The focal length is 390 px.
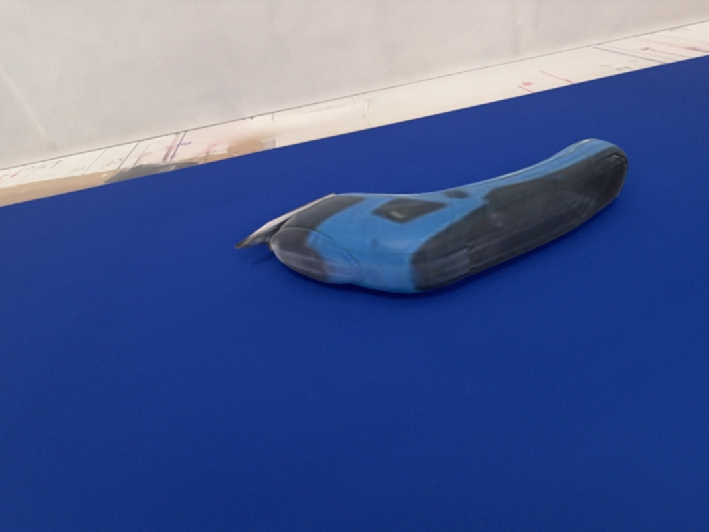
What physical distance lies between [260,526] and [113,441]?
2.84 inches

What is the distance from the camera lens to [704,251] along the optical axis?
173 mm

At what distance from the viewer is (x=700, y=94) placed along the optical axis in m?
0.312

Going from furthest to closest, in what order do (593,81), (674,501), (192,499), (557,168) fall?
1. (593,81)
2. (557,168)
3. (192,499)
4. (674,501)

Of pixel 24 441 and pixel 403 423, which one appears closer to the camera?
pixel 403 423

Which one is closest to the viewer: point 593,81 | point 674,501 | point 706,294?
point 674,501

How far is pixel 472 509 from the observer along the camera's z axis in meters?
0.111

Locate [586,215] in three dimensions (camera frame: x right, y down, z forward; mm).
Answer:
(119, -26, 192)

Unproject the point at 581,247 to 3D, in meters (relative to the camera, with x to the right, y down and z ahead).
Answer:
(0.115, -0.009, 0.190)

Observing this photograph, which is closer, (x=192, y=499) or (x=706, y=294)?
(x=192, y=499)

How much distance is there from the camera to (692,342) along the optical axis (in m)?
0.139

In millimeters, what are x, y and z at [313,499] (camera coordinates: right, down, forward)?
(-13, 73, 121)

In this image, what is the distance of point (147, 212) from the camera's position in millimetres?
307

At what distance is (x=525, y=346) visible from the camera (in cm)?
15.1

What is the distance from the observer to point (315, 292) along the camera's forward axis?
0.198 meters

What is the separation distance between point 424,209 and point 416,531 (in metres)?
0.122

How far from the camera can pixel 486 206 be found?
6.84 inches

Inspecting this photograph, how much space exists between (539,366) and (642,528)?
0.054 meters

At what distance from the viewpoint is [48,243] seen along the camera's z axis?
29.3 cm

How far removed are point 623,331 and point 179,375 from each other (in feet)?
0.606

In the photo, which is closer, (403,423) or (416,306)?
(403,423)

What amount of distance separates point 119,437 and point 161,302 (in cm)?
7.9

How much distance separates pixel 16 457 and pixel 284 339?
10.8 centimetres
